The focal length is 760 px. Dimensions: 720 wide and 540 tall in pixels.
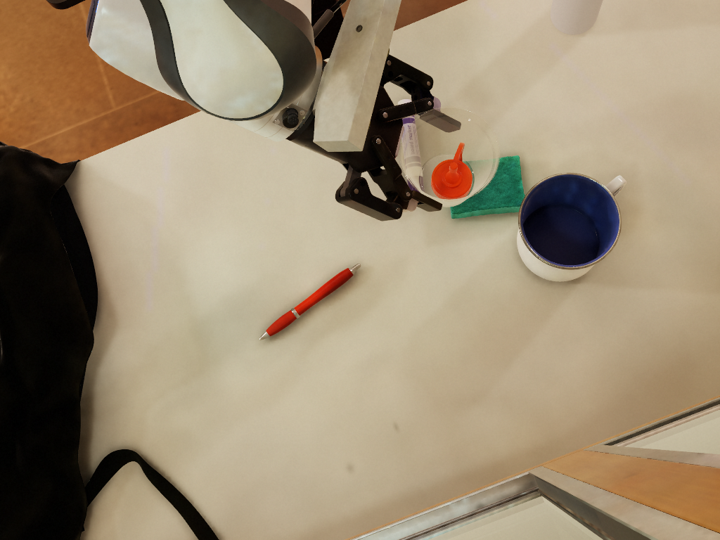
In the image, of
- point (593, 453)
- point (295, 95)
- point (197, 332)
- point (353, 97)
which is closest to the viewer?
point (295, 95)

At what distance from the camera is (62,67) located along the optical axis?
5.777 ft

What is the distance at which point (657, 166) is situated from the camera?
81.9 centimetres

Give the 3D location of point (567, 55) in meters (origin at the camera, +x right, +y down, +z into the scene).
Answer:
(0.235, -0.244, 0.859)

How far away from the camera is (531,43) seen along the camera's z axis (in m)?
0.867

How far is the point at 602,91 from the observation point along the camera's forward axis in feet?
2.770

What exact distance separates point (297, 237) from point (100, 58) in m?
1.139

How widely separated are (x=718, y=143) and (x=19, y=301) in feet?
2.519

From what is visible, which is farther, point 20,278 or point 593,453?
point 20,278

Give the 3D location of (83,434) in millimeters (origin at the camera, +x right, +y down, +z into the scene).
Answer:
(-306, 182, 837)

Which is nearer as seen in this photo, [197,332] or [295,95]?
[295,95]

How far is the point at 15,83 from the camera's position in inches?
69.57

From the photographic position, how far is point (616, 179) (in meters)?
0.751

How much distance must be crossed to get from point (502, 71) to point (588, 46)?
0.101 meters

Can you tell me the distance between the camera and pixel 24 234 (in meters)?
0.815

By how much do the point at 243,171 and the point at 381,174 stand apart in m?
0.239

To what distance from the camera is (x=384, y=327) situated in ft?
2.689
